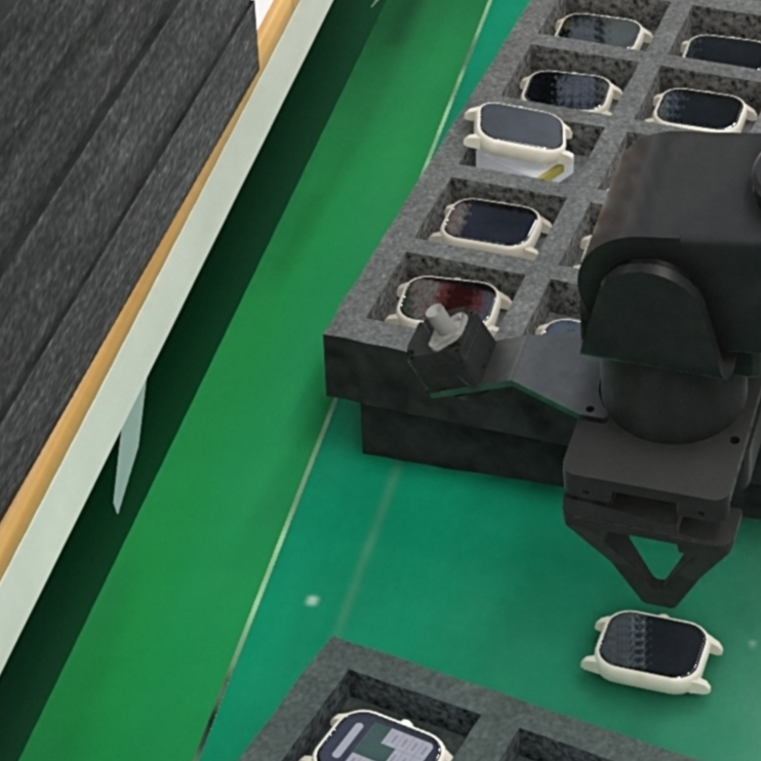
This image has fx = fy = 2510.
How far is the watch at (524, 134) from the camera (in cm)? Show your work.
Physical size ≈ 4.8 cm
Edges: (473, 124), (566, 142)
Apparent size = √((566 - 473)² + (142 - 124)²) = 95 px
Distance = focal length · physical size / apparent size = 2510 · 4.8 / 95 = 126.8 cm
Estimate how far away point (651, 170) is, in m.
0.904
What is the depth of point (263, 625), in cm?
111.2
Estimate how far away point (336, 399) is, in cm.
123.7
